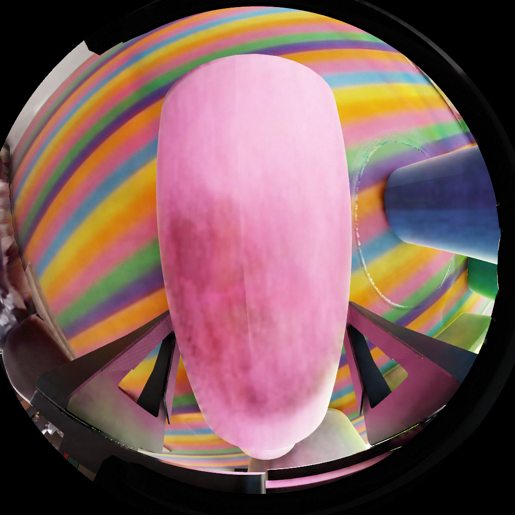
Work out how far the spot at (x=96, y=146) is from the camera's viewpoint.
Answer: It's roughly 12.5 cm from the lens.
How much should the claw move across and up or down to aim at the spot at (x=96, y=146)?
Answer: 16.7 cm to the left and 11.9 cm up in the tool frame.
Does the spot at (x=396, y=202) lie on the left-hand or right-hand side of the gripper?
Answer: Pretty sure it's right.
Tell me the sideways distance I'd have to cover to line up with the spot at (x=154, y=168).
Answer: About 8.6 cm to the left, I think.
The spot at (x=154, y=168) is how far from the camera?
Answer: Somewhere near 13.3 cm.
In the picture from the camera on the wrist, what's the up/down difference between the spot at (x=154, y=168) and the gripper's direction line?
Answer: Go 8.0 cm up.
Does the TCP fall short of the spot at (x=396, y=202) after 10 cm along its heading? (Y/N)
Answer: N
